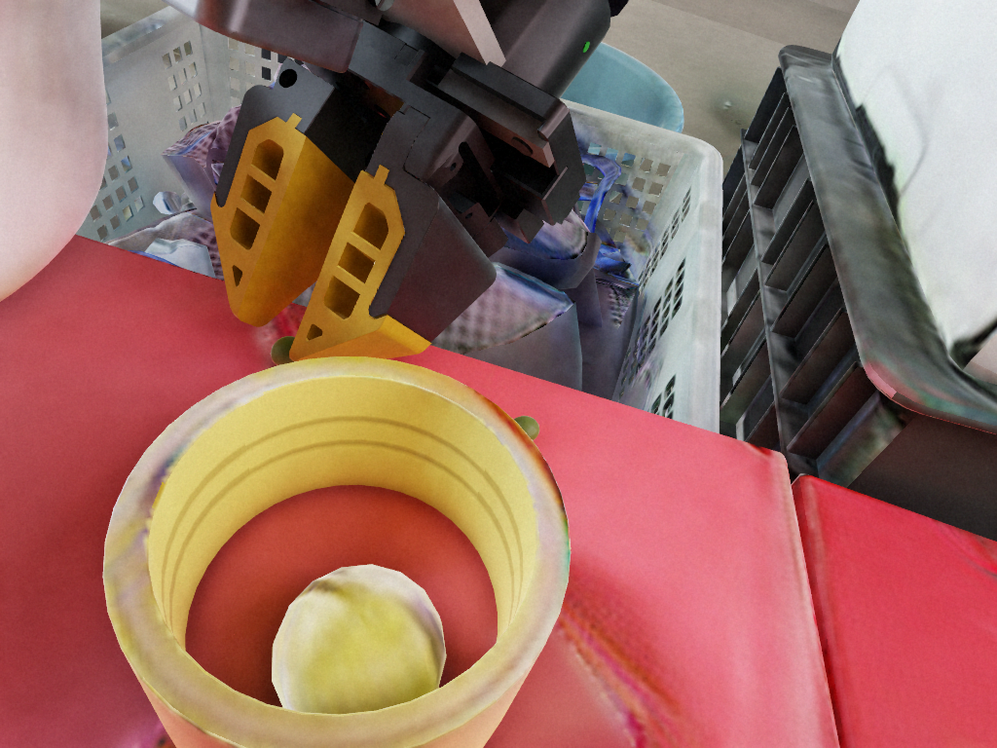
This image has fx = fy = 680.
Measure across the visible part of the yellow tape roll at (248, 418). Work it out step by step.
Real span ~ 8.9 cm
Edge pixels: (104, 552), (570, 552)
Span in the image = 570 - 104 = 466 px
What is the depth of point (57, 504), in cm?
17.6
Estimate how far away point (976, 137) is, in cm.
24.3
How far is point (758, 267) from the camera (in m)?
0.36
